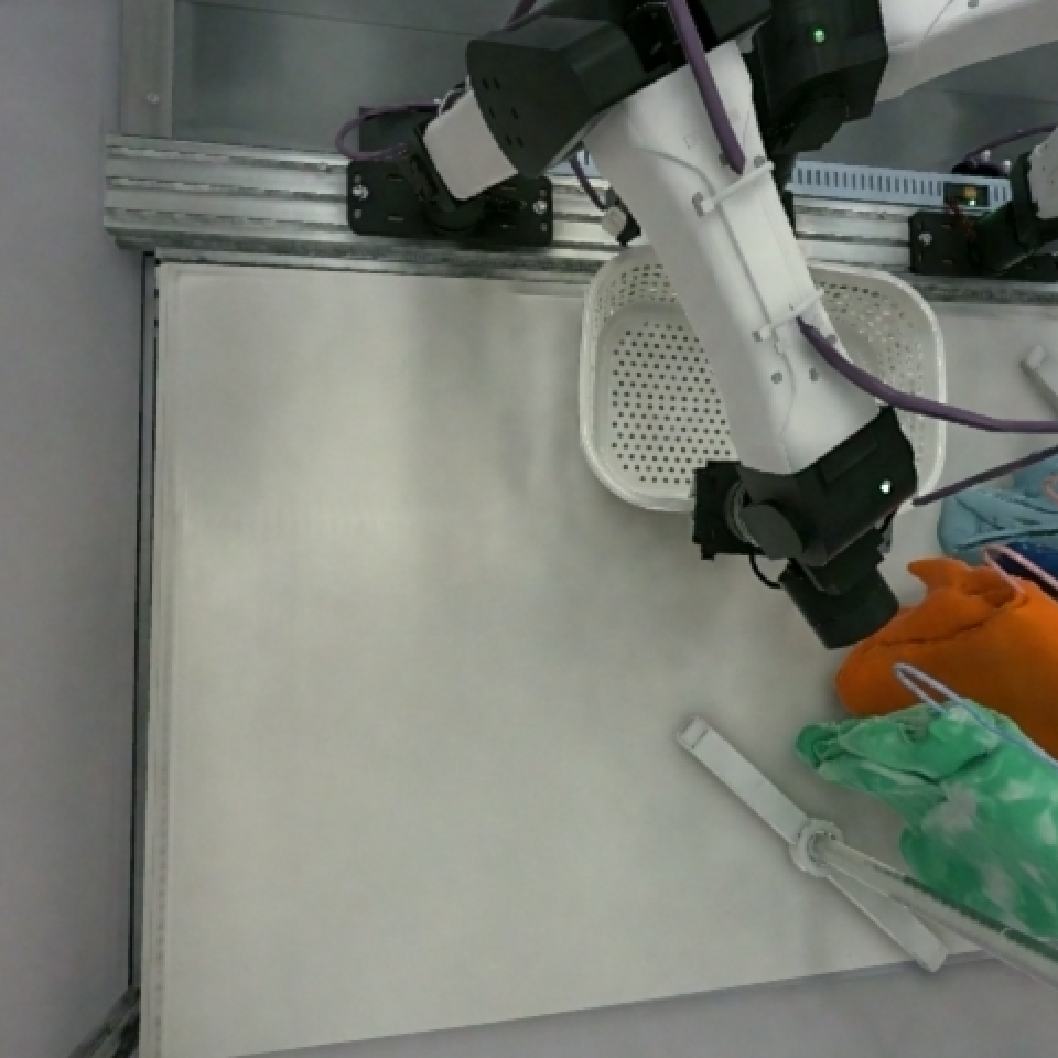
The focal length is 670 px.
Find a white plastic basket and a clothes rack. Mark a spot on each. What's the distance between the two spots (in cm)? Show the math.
White plastic basket: at (649, 309), depth ~ 68.9 cm
Clothes rack: at (823, 858), depth ~ 64.7 cm
Offset in the image plane ~ 56.9 cm
Depth offset = 68.9 - 64.7 = 4.2 cm
Total distance = sqrt(offset in the image plane**2 + depth offset**2) = sqrt(56.9**2 + 4.2**2) = 57.1 cm
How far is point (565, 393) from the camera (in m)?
0.684
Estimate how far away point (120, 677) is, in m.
0.638
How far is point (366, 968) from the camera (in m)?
0.614
